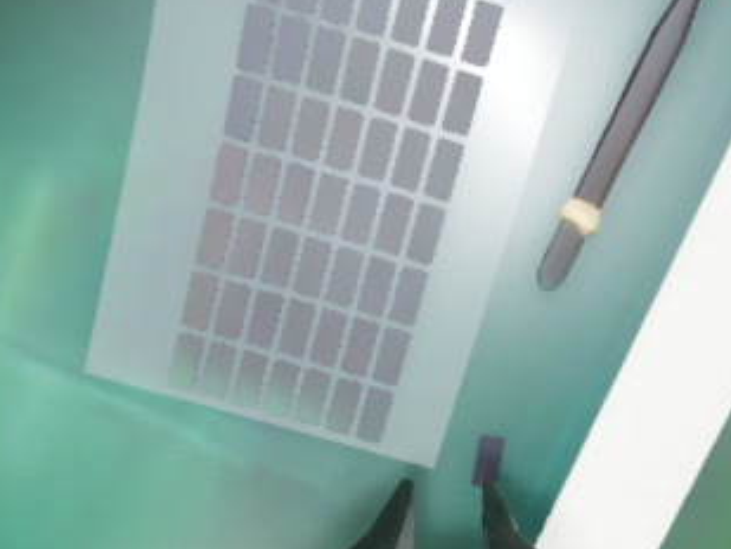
> Would you say the black tweezers at column 639, row 88 or pixel column 69, row 223 is farther from the camera?
a. pixel column 69, row 223 b. the black tweezers at column 639, row 88
a
> Would you say pixel column 389, row 533 or pixel column 303, row 547 is farther from the camera?
a. pixel column 303, row 547 b. pixel column 389, row 533
a
> Depth to pixel column 287, row 455, please.
a. 24cm b. 12cm
a
> Can you measure the black tweezers at column 639, row 88 to pixel column 602, row 242?
a. 5cm b. 7cm
a
> What is the distance between pixel column 303, row 547 and pixel column 69, row 223, measured point to point?
a. 4cm b. 7cm c. 13cm
c
